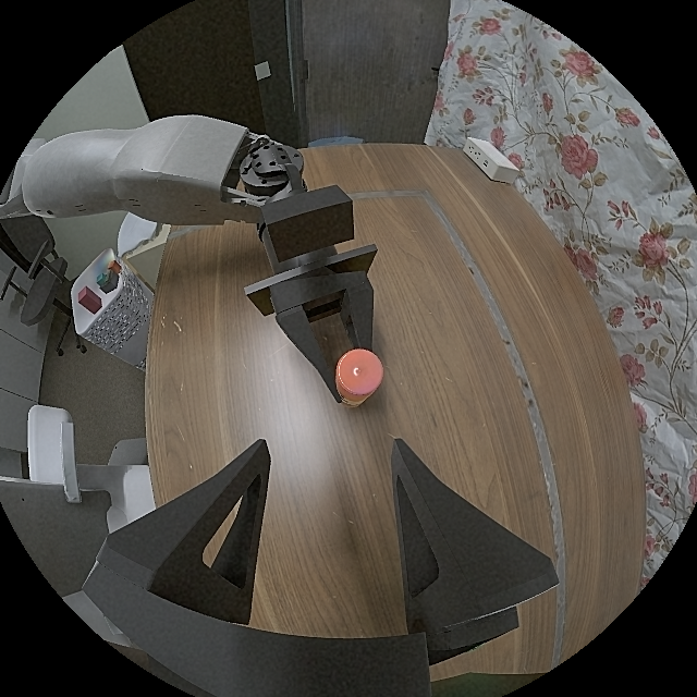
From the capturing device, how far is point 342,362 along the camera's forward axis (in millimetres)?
147

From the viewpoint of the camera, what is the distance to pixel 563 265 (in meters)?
0.359

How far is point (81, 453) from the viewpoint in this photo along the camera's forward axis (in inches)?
35.88

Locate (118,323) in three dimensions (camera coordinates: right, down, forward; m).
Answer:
(-0.832, -0.089, 0.688)

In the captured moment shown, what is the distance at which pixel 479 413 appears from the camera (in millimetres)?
261

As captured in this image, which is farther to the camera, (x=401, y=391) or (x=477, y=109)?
(x=477, y=109)

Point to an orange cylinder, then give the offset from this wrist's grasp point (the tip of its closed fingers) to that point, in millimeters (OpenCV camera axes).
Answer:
[366,366], offset (18, -33, 43)

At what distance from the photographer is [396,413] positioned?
26.0cm

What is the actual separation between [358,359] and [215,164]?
202mm

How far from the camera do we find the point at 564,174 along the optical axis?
28.1 centimetres

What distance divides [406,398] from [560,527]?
0.939 feet

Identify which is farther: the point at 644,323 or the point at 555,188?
the point at 555,188

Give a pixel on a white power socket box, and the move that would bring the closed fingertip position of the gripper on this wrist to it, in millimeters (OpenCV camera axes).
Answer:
[481,156], offset (314, -483, 329)

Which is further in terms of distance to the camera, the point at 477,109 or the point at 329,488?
the point at 477,109

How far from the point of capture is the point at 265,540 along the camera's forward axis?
206 mm

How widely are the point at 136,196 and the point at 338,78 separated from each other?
5.617 feet

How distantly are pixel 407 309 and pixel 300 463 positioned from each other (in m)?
0.209

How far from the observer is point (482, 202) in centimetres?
40.4

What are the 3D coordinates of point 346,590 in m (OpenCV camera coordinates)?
(-0.002, 0.248, 0.187)
